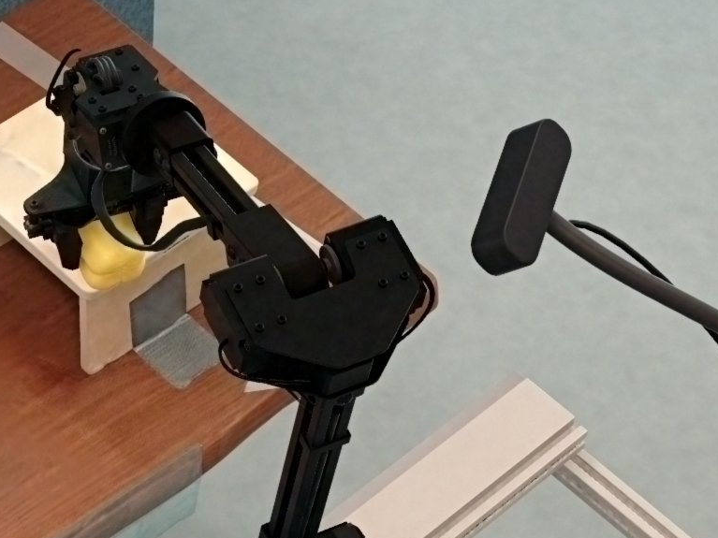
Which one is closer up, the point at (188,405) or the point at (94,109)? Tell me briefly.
Should be the point at (94,109).
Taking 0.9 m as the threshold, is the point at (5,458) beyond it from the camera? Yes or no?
Yes.
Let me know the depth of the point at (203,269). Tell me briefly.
Looks like 1.81 m.
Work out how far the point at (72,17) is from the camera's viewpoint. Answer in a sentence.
The point at (72,17) sits about 2.01 m away.
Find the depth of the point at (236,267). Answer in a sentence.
Its depth is about 1.31 m.
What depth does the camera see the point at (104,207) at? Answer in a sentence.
I'd estimate 1.50 m.
